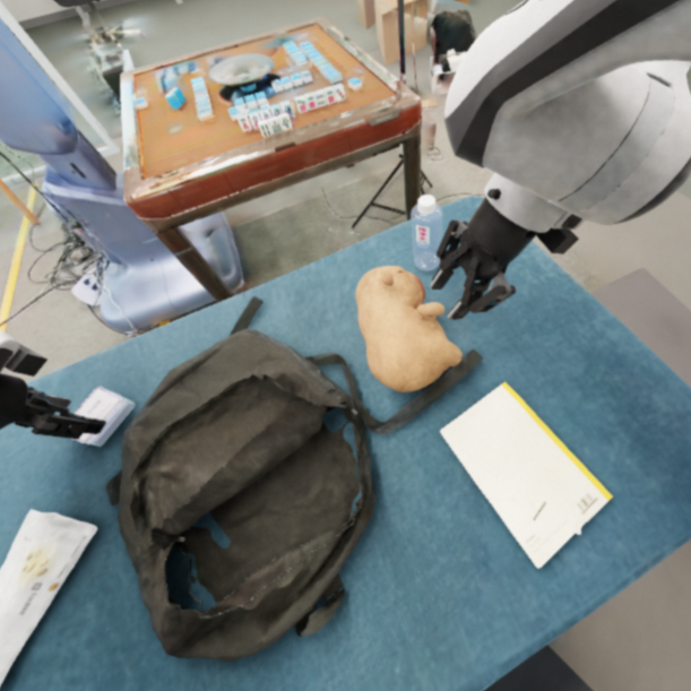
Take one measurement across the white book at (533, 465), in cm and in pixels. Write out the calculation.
Physical span ≈ 14.4 cm
Endpoints: (488, 500), (563, 444)
Span in pixels = √((563 - 488)² + (500 - 444)²) = 94 px
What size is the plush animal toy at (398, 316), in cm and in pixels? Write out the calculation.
Physical span ≈ 20.2 cm
Endpoints: (379, 266), (425, 386)
Span in pixels = √((425 - 379)² + (386 - 266)²) = 129 px
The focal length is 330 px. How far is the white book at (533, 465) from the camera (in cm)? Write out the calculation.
Depth = focal length × physical span / span in pixels = 330 × 14.4 / 94 = 50.6 cm
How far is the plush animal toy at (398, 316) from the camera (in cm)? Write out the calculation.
Depth = focal length × physical span / span in pixels = 330 × 20.2 / 129 = 51.7 cm
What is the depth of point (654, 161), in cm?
21.3
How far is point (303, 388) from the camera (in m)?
0.55
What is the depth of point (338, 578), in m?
0.45
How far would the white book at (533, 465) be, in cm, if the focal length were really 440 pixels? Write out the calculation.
Depth = focal length × physical span / span in pixels = 440 × 14.4 / 94 = 67.4 cm
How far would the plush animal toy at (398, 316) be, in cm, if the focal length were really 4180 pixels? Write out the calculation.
Depth = focal length × physical span / span in pixels = 4180 × 20.2 / 129 = 654.5 cm
